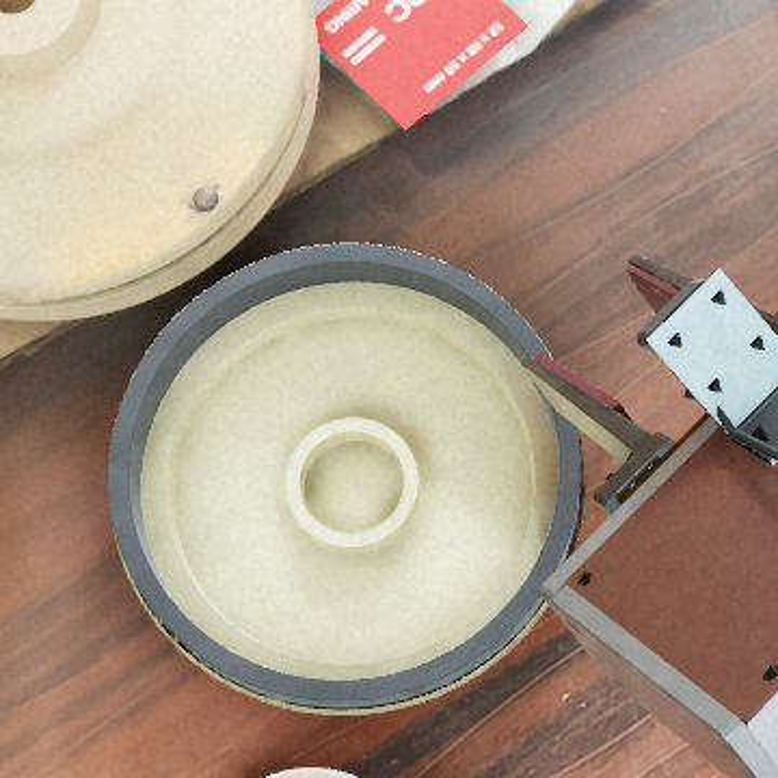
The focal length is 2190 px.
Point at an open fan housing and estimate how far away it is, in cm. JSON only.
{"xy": [357, 547], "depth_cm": 72.7}
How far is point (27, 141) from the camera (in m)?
0.702
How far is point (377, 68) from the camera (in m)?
0.766
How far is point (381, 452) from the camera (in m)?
0.748
